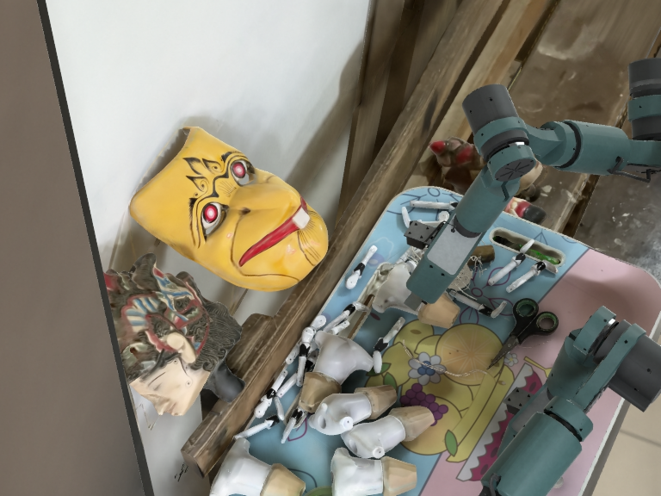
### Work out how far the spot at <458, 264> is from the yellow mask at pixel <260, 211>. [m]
That's roughly 0.27 metres.

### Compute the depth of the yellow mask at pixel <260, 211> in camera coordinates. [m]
1.77 metres.

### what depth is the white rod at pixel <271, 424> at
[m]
I'd estimate 1.73 metres.

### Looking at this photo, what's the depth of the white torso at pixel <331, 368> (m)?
About 1.75 metres.

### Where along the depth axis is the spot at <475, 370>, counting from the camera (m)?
Somewhere near 1.80 metres.

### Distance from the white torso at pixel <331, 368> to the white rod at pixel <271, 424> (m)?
Roughly 0.10 metres in a straight line.

